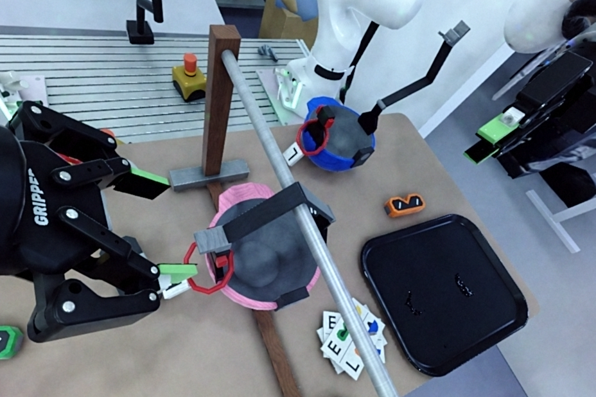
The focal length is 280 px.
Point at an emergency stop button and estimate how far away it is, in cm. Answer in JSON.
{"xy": [186, 73], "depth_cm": 74.6}
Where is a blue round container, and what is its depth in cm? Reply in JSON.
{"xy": [354, 141], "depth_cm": 65.1}
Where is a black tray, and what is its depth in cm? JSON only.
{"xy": [431, 320], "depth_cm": 53.9}
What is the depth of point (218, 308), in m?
0.456
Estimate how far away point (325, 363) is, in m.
0.460
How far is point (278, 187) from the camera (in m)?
0.588
